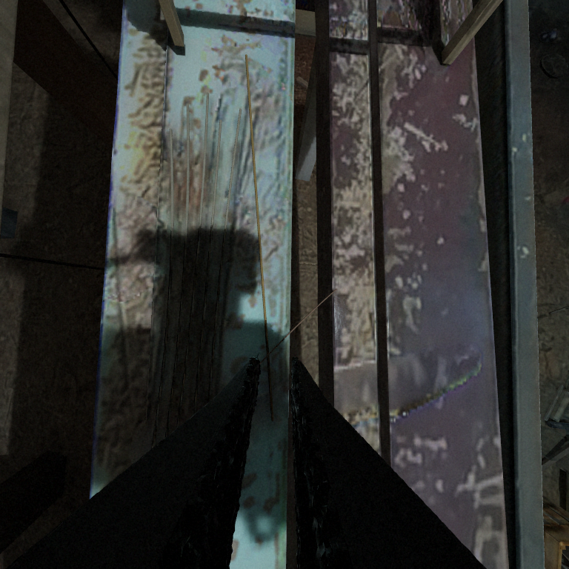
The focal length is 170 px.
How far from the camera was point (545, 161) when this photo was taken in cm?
83.8

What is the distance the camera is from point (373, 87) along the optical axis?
142mm

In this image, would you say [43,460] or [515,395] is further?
[43,460]

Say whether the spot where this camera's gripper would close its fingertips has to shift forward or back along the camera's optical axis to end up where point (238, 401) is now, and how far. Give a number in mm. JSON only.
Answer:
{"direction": "back", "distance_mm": 39}

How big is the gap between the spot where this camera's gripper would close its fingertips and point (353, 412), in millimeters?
88

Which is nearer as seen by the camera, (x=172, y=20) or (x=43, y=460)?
(x=172, y=20)

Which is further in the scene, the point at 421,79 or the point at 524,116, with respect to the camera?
the point at 524,116

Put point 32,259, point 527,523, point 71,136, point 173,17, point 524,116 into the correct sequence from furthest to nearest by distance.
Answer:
point 71,136, point 32,259, point 524,116, point 527,523, point 173,17

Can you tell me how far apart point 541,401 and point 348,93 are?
4.866 ft

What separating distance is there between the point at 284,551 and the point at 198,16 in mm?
393

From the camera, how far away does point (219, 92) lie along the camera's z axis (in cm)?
12.8

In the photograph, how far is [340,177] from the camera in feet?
0.456

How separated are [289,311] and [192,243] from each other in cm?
8.5

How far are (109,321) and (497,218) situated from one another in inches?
15.48

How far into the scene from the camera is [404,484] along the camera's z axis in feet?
0.105

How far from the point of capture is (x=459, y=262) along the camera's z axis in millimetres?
131

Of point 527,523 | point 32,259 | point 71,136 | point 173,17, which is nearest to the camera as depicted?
point 173,17

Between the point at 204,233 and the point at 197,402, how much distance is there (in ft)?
0.387

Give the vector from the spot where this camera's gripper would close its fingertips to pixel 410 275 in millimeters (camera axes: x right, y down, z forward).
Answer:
(100, -52, 36)

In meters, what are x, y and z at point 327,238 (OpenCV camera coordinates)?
(0.037, -0.040, 0.145)

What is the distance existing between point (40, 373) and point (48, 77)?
0.794m

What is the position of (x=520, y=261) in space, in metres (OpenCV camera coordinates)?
(0.255, -0.025, 0.183)

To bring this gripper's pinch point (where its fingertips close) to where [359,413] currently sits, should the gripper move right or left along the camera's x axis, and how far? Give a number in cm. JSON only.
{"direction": "right", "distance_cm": 6.3}

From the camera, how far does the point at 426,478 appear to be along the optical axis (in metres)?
0.122

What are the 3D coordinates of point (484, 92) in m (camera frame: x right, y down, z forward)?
(0.253, -0.242, 0.215)

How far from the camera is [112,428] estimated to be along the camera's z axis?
0.391 feet

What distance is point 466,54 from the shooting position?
0.140 meters
